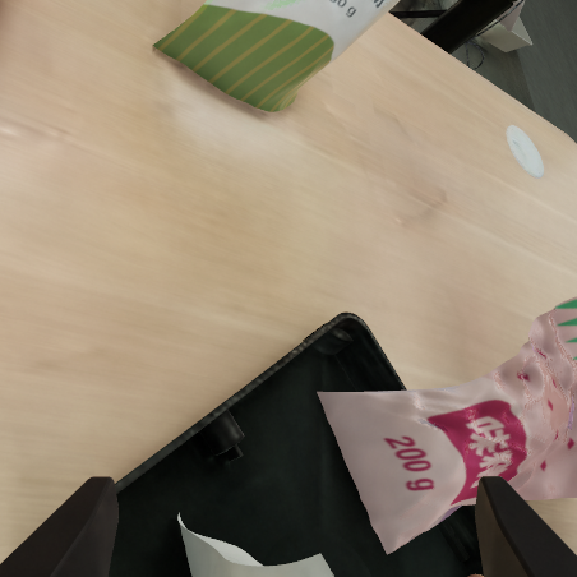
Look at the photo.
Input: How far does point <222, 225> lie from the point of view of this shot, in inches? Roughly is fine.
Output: Around 21in.
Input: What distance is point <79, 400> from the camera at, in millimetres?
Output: Roughly 401mm.
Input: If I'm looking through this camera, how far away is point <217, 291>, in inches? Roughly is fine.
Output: About 20in from the camera.
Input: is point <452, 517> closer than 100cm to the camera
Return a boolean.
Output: True
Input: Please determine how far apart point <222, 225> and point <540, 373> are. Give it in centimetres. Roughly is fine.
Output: Close to 24cm.
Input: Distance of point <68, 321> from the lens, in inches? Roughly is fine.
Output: Maybe 16in.
